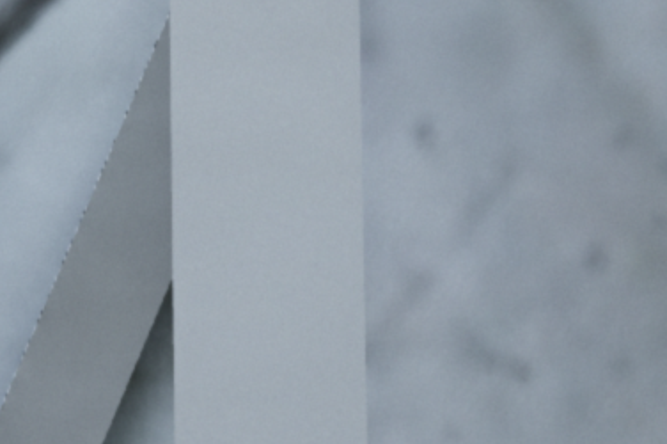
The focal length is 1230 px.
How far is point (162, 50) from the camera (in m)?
0.135
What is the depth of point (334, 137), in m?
0.076
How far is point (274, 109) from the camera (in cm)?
7.6
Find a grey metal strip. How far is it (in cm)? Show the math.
Position in the image: (274, 324)
Edges: (173, 313), (364, 311)
Size in pixels = sqrt((364 - 173)^2 + (313 - 311)^2) = 191 px
Actual size: about 1.2 cm
Depth = focal length * actual size / size in pixels = 1230 * 1.2 / 191 = 7.7 cm
